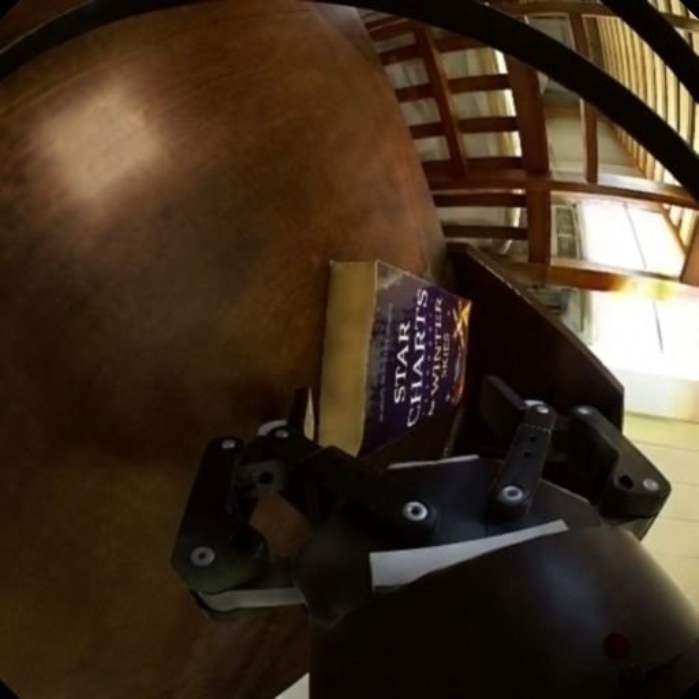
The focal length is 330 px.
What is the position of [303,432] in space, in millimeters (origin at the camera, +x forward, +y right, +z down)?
(119, -17, 31)

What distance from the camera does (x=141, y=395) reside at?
0.10 m

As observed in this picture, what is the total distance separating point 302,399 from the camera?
141 mm

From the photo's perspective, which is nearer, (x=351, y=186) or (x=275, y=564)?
(x=275, y=564)

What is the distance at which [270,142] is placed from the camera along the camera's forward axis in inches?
5.09

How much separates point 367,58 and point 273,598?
300mm

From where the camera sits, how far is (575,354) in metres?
0.36

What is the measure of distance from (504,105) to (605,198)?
87.2cm

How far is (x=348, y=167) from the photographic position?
0.585 ft

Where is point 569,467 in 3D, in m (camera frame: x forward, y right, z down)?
(0.109, 0.091, 0.049)

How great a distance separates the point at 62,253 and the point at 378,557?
0.388 ft

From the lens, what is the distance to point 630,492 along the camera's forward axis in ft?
0.21

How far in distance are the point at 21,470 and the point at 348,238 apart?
19.2 centimetres

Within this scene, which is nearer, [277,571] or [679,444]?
[277,571]

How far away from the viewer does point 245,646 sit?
0.468 feet

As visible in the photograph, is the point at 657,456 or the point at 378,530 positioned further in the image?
the point at 657,456

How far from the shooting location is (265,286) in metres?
0.14

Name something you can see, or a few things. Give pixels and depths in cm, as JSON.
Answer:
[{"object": "dark blue book", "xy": [369, 344], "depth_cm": 16.2}]
